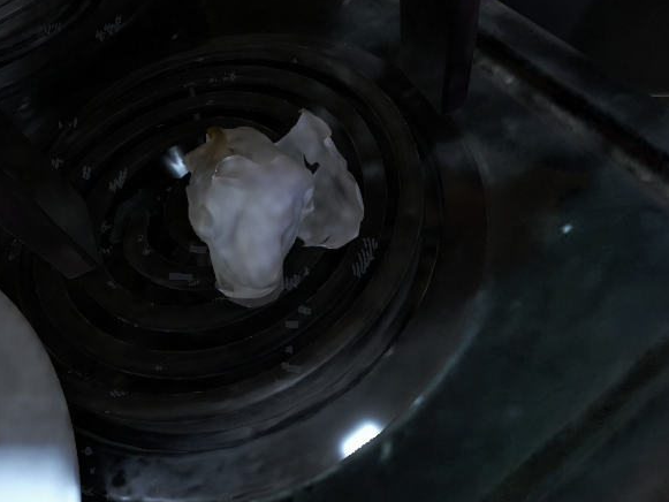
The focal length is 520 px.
distant one of the surface at (445, 73), the surface at (305, 204) ... The surface at (305, 204).
the surface at (401, 394) depth estimate ... 15 centimetres.
the surface at (118, 382) depth ... 18 centimetres.
closer to viewer the surface at (55, 241) vs the surface at (532, 435) ... The surface at (55, 241).
the surface at (549, 164) range from camera ... 18 centimetres.
true distance the surface at (532, 435) to the surface at (445, 73) ... 10 centimetres.
direct distance the surface at (55, 241)–the surface at (401, 394) ... 9 centimetres.
d(the surface at (305, 204), the surface at (118, 382)) ... 9 centimetres.
